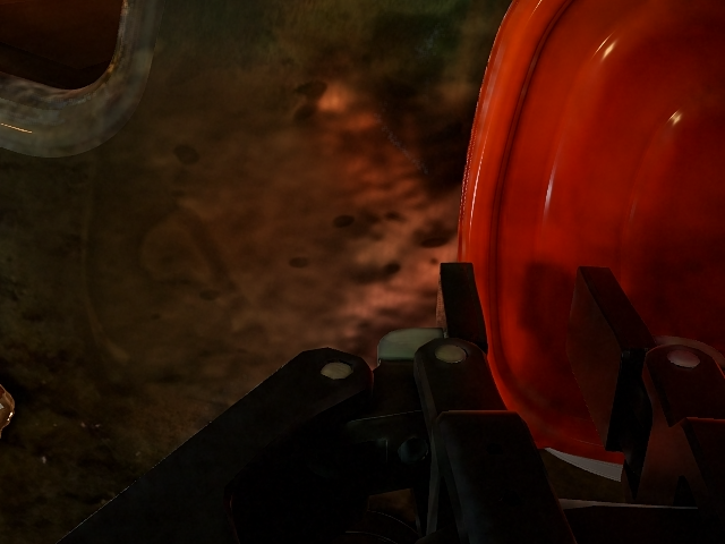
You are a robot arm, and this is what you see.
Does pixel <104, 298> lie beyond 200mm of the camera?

yes

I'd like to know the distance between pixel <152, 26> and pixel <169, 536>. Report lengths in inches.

9.5in

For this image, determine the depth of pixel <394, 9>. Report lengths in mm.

277mm

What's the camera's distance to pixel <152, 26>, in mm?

287mm

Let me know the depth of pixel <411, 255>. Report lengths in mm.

311mm

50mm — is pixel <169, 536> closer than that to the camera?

no

